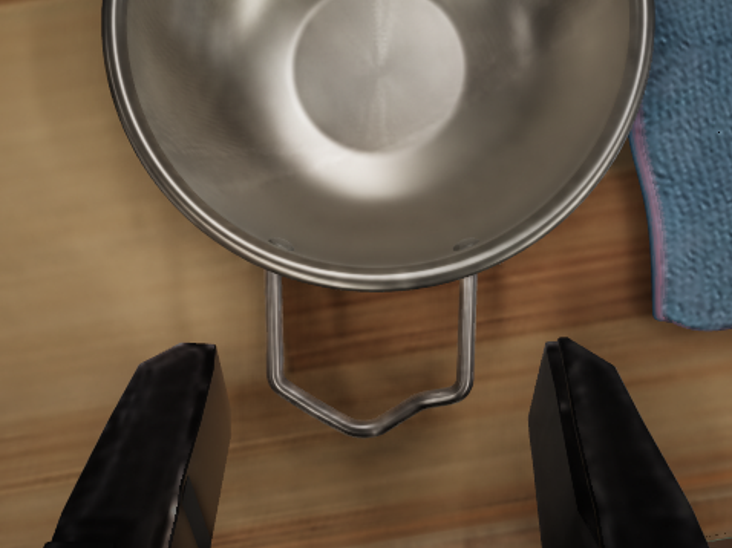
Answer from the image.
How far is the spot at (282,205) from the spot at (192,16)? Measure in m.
~0.042 meters
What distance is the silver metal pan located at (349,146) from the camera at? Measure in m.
~0.162 meters
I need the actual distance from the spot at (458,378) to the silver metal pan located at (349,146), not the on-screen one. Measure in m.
~0.057 meters
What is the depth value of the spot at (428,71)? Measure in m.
~0.163 meters
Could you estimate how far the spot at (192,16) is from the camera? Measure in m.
~0.154 meters
